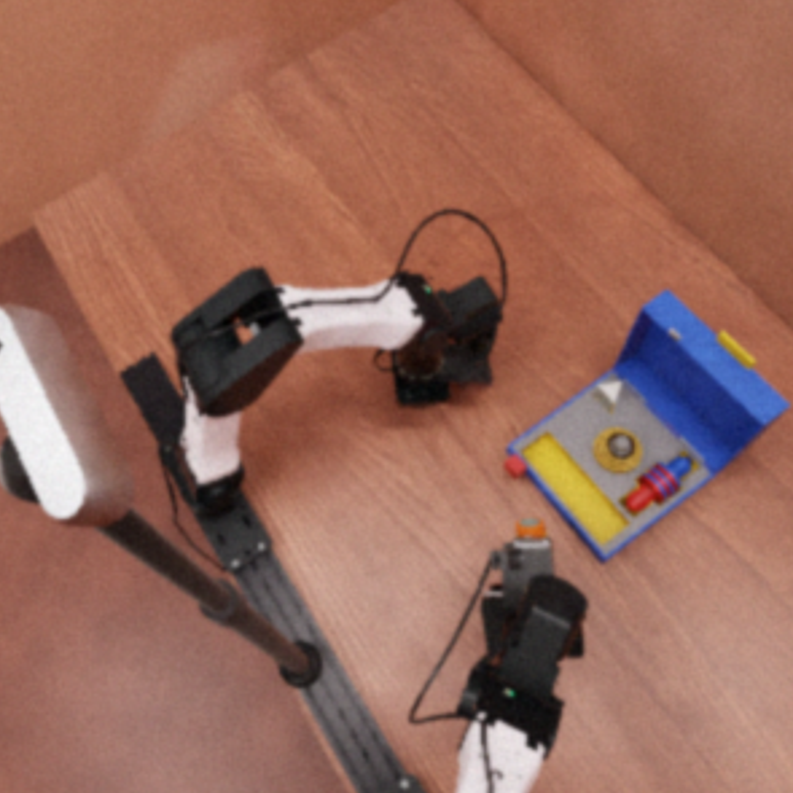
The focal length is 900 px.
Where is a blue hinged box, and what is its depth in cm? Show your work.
Pixel: (662, 358)
Endpoints: (559, 514), (733, 340)
Size in the image = √((733 - 559)² + (514 - 340)²) = 246 px
Real size ≈ 30.2 cm
Depth = focal length · real size / size in the image = 900 · 30.2 / 246 = 110.5 cm
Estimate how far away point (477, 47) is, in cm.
151.8
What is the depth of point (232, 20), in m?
1.411
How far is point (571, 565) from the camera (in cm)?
112.6
